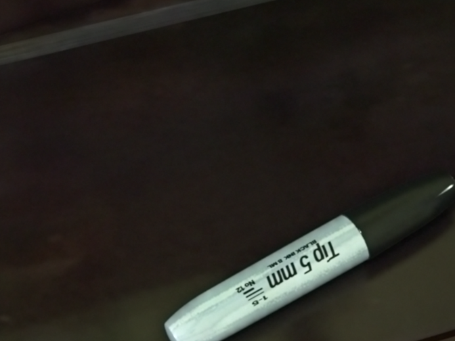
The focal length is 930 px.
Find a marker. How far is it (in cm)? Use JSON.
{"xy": [309, 254], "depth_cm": 36.9}
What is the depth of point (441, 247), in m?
0.39
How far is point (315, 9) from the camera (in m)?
0.48
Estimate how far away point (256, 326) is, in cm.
36.9
